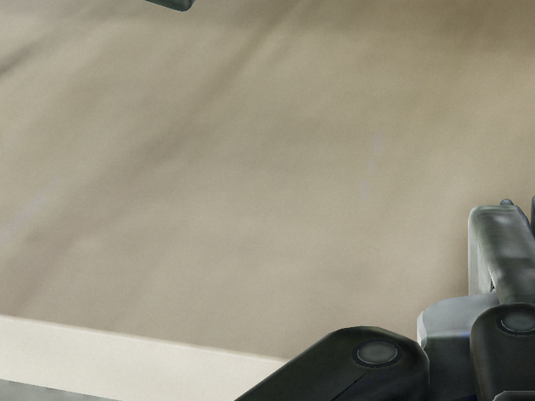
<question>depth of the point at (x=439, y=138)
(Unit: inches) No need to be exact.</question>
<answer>about 9 in</answer>
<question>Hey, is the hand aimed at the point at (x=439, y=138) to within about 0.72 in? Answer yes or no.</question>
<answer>yes</answer>
